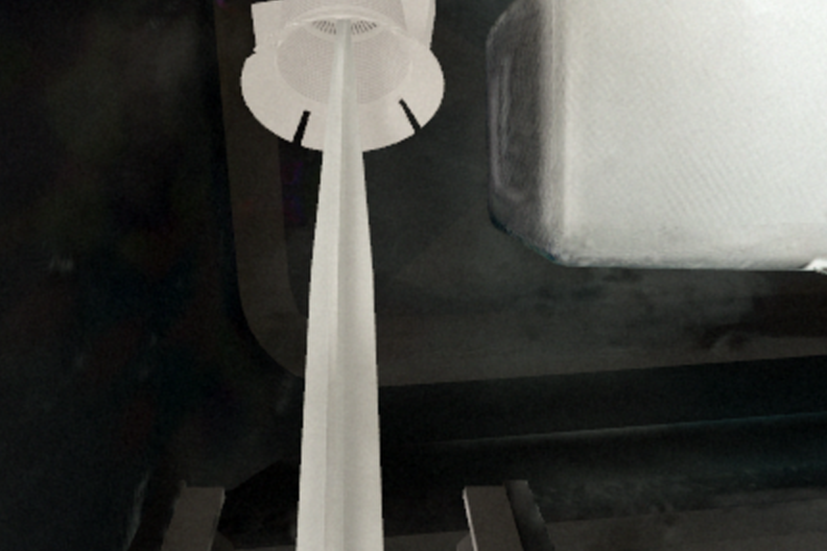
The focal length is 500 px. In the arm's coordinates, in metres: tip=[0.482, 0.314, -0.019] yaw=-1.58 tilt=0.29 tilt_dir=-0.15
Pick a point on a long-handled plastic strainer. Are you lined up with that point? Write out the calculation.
Long-handled plastic strainer: pixel (342, 515)
Going straight down, the gripper lands at: (343, 380)
Error right in the picture: about -0.001 m
Error up in the picture: about -0.030 m
Picture right, in the arm's axes = (cos(yaw), sin(yaw)) = (cos(-1.58), sin(-1.58)) = (-0.009, -1.000)
Picture up, in the arm's axes = (-sin(yaw), cos(yaw)) = (1.000, -0.009)
Move = error right * picture right + error up * picture up = -0.001 * (-0.009, -1.000) + (-0.030) * (1.000, -0.009) = (-0.030, 0.001) m
Target = tip + move = (0.482, 0.314) + (-0.030, 0.001) = (0.452, 0.315) m
Distance to move = sqrt((-0.030)^2 + 0.001^2) = 0.030 m
Lined up (within 0.02 m)? 0.030 >= 0.02, so no
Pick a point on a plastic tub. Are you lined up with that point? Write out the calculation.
Plastic tub: pixel (810, 158)
Going straight down, the gripper lands at: (343, 380)
Error right in the picture: about 0.153 m
Error up in the picture: about 0.068 m
Picture right, in the arm's axes = (cos(yaw), sin(yaw)) = (cos(-1.58), sin(-1.58)) = (-0.009, -1.000)
Picture up, in the arm's axes = (-sin(yaw), cos(yaw)) = (1.000, -0.009)
Move = error right * picture right + error up * picture up = 0.153 * (-0.009, -1.000) + 0.068 * (1.000, -0.009) = (0.067, -0.154) m
Target = tip + move = (0.482, 0.314) + (0.067, -0.154) = (0.549, 0.160) m
Distance to move = sqrt(0.067^2 + (-0.154)^2) = 0.168 m
Lined up (within 0.02 m)? 0.168 >= 0.02, so no
